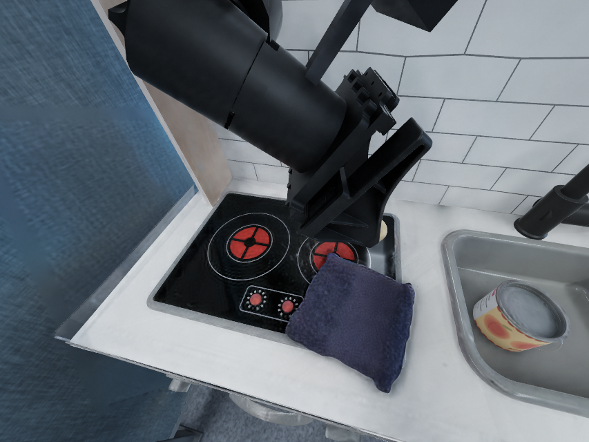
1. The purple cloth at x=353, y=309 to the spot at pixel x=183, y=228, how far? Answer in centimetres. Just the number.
25.2
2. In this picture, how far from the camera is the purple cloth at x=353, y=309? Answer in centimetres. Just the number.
21.3
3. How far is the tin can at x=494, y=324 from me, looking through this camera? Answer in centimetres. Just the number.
22.5
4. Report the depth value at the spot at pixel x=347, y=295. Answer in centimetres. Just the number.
22.3
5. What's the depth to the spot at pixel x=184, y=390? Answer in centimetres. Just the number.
25.2
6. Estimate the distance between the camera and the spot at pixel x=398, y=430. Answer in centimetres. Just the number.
16.1
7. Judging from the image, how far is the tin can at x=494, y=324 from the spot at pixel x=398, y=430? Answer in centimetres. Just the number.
16.6
